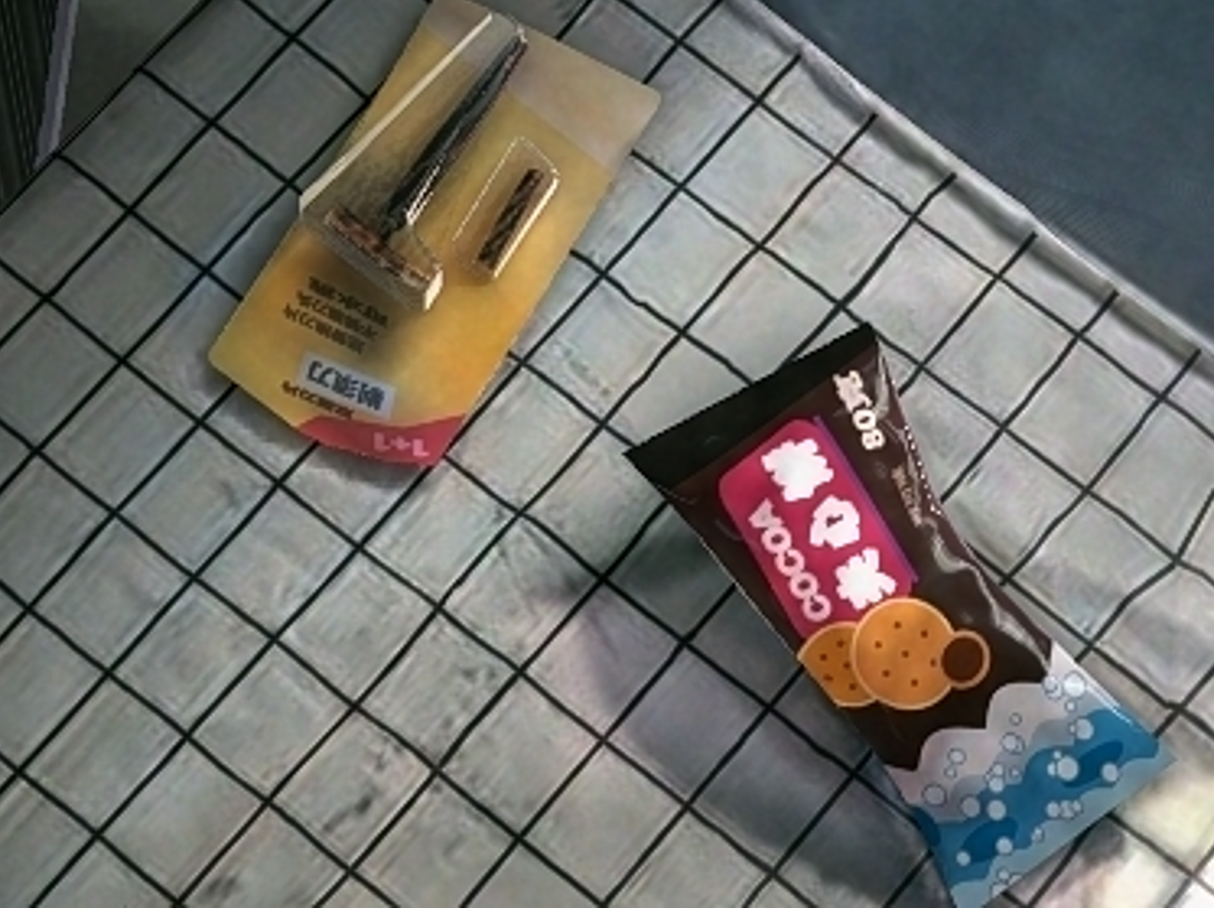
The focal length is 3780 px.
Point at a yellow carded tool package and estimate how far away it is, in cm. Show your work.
Pixel: (434, 278)
Edge pixels: (329, 168), (539, 299)
Span in pixels = sqrt((539 - 329)^2 + (299 - 168)^2) = 248 px
True span: about 9.3 cm
Distance from the camera = focal length * true span / span in pixels = 3780 * 9.3 / 248 = 141.8 cm
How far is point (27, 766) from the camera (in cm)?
134.2
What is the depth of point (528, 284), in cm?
141.8
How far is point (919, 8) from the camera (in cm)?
148.2
